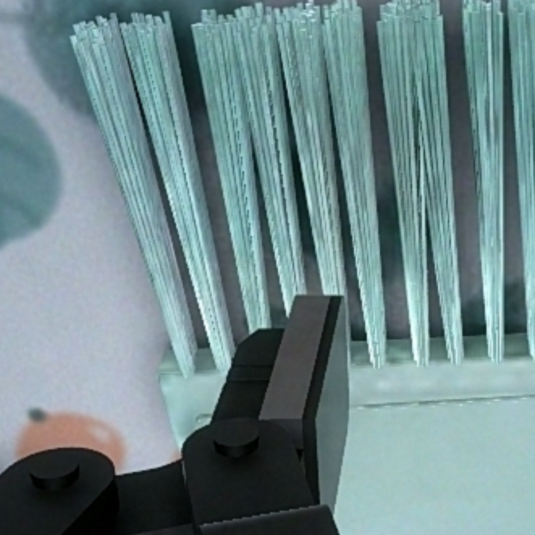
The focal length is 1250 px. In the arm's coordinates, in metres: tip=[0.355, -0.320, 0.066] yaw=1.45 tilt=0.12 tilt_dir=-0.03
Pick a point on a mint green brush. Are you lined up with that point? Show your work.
Mint green brush: pixel (532, 443)
Going straight down, the gripper lands at: (486, 257)
Offset right in the image: about 0.009 m
Offset up in the image: about -0.038 m
Image right, in the arm's axes = (cos(yaw), sin(yaw)) = (cos(1.45), sin(1.45)) = (0.121, 0.993)
Image up, in the arm's axes = (-sin(yaw), cos(yaw)) = (-0.993, 0.121)
Move = offset right * image right + offset up * image up = 0.009 * (0.121, 0.993) + (-0.038) * (-0.993, 0.121) = (0.039, 0.004) m
Goal = tip + move = (0.355, -0.320) + (0.039, 0.004) = (0.394, -0.316) m
Distance to move = sqrt(0.039^2 + 0.004^2) = 0.039 m
Lined up (within 0.02 m)? 0.039 >= 0.02, so no
